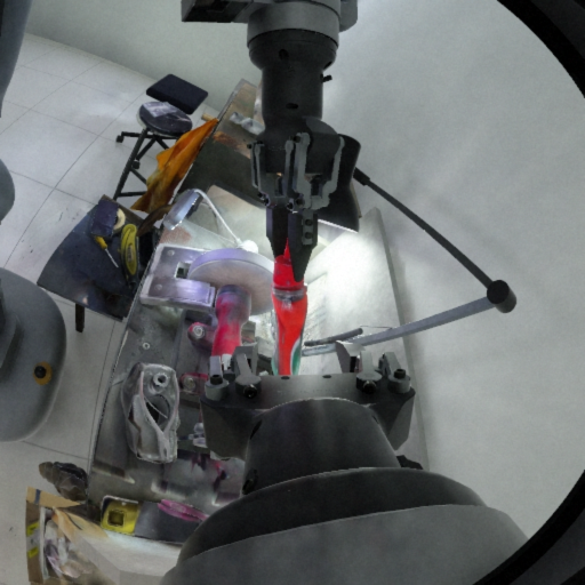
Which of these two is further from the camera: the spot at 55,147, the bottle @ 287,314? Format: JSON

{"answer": "spot at 55,147"}

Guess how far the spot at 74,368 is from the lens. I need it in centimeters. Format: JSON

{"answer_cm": 94.3}

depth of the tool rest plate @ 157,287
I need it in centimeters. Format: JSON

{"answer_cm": 38.3}

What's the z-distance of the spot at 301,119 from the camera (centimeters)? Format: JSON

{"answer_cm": 18.9}

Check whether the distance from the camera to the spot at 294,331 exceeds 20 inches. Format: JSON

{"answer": false}

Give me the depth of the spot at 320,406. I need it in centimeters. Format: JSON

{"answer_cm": 8.6}

